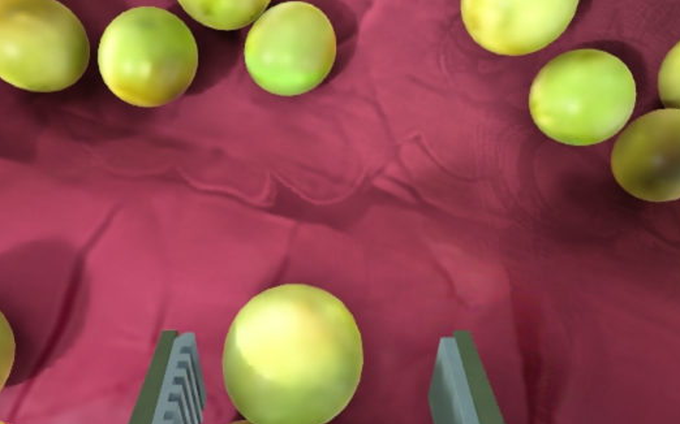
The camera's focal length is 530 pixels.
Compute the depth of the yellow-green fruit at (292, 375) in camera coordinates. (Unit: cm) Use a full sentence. Along the camera's viewing axis, the yellow-green fruit at (292, 375) is 11.2 cm out.
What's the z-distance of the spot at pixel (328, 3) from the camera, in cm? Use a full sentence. From where the picture was taken, the spot at pixel (328, 3) is about 20.3 cm away.
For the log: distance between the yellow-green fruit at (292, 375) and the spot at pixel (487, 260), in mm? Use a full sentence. In the real scene, the yellow-green fruit at (292, 375) and the spot at pixel (487, 260) are separated by 91 mm, point to point.
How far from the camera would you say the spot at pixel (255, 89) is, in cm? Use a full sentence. The camera is separated from the spot at pixel (255, 89) by 20.3 cm.
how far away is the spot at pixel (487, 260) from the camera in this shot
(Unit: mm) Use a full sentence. In this image, the depth of the spot at pixel (487, 260) is roughly 179 mm.
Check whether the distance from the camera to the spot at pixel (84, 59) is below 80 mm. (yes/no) No
